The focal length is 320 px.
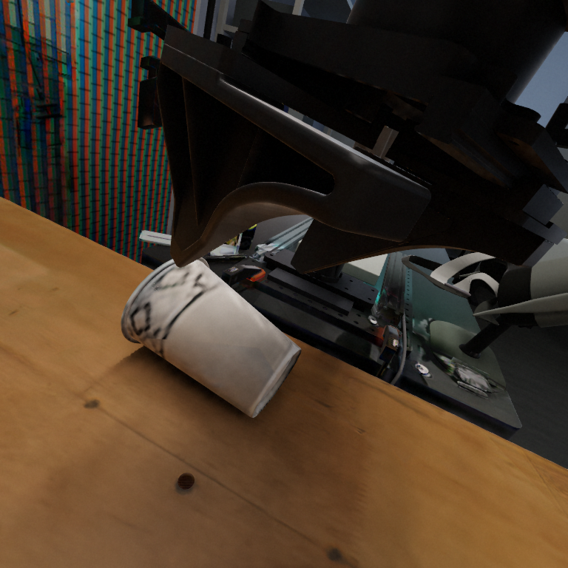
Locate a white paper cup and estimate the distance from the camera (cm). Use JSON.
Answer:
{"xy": [236, 372], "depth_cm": 17.4}

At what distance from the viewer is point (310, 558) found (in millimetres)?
143

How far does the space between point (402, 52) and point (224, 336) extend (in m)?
0.149

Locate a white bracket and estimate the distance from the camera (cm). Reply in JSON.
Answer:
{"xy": [165, 241], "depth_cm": 54.3}

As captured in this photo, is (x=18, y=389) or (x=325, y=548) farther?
(x=18, y=389)

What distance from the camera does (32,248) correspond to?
29.1 centimetres

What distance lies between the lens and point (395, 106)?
10.5 cm

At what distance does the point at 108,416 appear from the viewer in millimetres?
173

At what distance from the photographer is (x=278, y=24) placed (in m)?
0.097

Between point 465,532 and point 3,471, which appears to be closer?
point 3,471

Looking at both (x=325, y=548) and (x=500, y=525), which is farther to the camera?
(x=500, y=525)

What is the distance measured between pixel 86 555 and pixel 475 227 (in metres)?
0.200

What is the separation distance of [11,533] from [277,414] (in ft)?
0.435

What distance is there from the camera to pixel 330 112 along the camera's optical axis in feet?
0.304

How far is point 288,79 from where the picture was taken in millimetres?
109

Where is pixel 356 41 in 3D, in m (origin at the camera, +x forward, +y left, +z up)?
(0.075, -0.017, 0.058)

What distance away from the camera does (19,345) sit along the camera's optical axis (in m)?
0.197

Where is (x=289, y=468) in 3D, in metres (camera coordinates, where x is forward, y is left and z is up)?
(0.177, -0.003, -0.104)

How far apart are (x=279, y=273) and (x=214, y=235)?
0.416 metres
